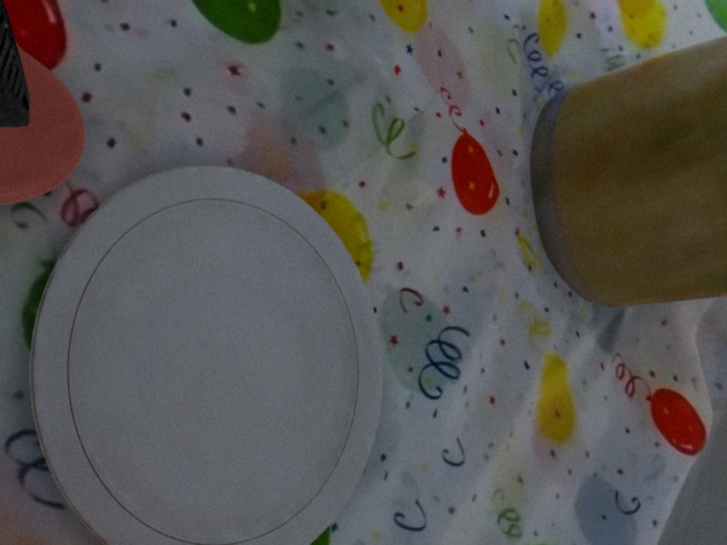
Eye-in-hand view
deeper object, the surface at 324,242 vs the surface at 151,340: surface at 324,242
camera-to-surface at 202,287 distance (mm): 315
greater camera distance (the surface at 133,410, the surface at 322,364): surface at 322,364
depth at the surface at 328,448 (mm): 341
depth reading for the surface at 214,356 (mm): 315
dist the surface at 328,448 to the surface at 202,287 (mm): 85
